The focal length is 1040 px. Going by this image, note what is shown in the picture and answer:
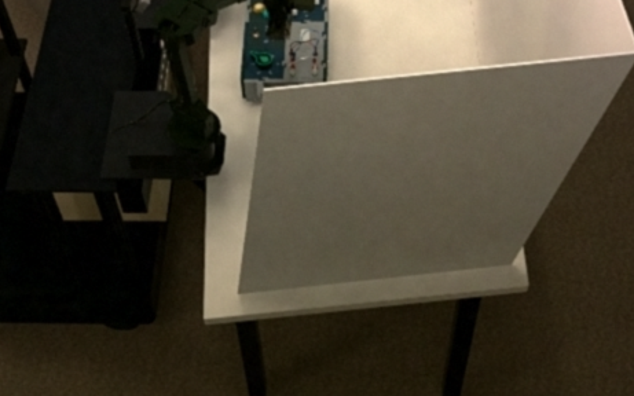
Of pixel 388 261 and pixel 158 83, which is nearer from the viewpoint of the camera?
pixel 388 261

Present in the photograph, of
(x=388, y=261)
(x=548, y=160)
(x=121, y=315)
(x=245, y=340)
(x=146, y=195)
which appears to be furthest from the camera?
(x=121, y=315)

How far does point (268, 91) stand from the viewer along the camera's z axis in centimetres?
171.5

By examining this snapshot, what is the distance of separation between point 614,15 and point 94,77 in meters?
1.341

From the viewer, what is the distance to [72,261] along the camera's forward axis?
113.39 inches

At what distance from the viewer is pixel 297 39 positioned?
2.703 meters

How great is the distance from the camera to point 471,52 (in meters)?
2.770

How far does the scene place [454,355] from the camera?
275.8 cm

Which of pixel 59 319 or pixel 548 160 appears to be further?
pixel 59 319

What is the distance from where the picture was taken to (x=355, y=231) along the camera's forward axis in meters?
2.170

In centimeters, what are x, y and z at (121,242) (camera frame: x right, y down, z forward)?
(-52.5, 12.0, 279.1)

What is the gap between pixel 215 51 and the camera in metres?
2.795

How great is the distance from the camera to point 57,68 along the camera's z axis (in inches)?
103.92

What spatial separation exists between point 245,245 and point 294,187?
0.785ft

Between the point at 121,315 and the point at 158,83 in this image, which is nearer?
the point at 158,83

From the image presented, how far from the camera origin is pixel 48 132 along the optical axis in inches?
99.20

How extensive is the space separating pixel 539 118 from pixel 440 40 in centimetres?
96.4

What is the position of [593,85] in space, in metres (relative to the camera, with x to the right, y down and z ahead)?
(0.480, -0.195, 1.807)

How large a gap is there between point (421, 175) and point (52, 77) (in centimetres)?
109.7

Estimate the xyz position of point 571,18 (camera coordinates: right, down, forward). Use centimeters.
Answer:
(49.6, -35.0, 202.9)

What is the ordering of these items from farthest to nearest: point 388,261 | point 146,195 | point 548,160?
point 146,195, point 388,261, point 548,160

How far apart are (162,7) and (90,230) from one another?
1.168m

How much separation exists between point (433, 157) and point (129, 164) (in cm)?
82.7
